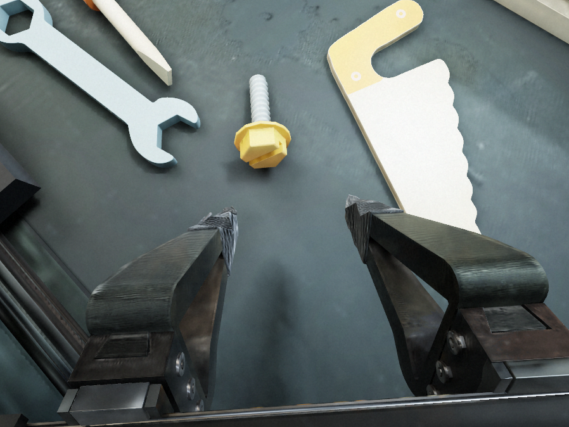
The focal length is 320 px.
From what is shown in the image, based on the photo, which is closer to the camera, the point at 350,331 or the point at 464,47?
the point at 350,331

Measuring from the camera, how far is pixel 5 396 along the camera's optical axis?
0.586 feet

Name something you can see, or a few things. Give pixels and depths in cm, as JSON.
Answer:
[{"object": "toy screwdriver", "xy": [103, 2], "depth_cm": 20.6}, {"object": "yellow screw", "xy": [264, 135], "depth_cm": 18.1}, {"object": "toy saw", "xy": [407, 134], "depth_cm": 21.2}]

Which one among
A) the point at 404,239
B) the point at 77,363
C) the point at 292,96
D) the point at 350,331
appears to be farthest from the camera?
the point at 292,96

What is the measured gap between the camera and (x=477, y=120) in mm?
223

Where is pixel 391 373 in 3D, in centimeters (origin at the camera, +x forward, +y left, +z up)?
(19.2, -6.3, -9.5)

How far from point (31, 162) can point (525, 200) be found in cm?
32.0

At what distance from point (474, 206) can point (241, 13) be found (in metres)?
0.202

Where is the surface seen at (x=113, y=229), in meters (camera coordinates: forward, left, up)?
(0.198, 0.107, -0.010)

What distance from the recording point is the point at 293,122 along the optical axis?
0.216 metres

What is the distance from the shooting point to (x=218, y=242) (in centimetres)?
11.5

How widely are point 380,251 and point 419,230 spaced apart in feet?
0.097

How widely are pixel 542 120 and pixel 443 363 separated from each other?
0.221 meters

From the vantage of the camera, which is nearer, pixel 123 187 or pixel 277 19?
pixel 123 187

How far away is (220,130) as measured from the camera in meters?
0.212

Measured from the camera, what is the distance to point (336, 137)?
0.216m

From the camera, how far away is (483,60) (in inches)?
9.09

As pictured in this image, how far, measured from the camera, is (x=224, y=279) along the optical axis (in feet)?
0.406
